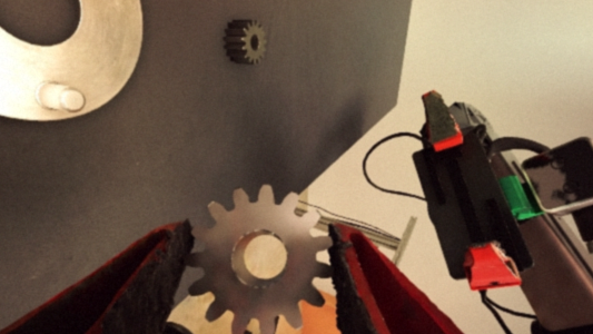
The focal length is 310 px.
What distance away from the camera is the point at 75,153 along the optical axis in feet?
0.701

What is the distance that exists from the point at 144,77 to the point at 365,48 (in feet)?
1.863

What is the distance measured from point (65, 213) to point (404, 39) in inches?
41.15

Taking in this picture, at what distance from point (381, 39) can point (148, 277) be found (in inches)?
33.24

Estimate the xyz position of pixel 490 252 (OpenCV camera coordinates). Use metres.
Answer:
(0.095, 0.042, 0.156)

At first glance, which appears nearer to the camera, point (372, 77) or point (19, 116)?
point (19, 116)

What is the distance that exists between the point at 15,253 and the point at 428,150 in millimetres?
310

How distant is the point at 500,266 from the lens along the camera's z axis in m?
0.169

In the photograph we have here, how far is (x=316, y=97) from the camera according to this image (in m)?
0.540

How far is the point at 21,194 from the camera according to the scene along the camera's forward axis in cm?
19.0

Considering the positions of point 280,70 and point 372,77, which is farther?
point 372,77

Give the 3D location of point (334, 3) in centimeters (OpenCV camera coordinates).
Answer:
(6.1, -26.6, 52.7)

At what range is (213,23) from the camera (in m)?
0.303

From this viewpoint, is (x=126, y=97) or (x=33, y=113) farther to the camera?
(x=126, y=97)

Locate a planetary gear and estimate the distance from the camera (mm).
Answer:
[227, 282], 84 mm

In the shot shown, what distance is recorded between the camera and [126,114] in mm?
242

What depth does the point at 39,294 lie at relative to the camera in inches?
8.24

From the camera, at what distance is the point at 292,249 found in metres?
0.087
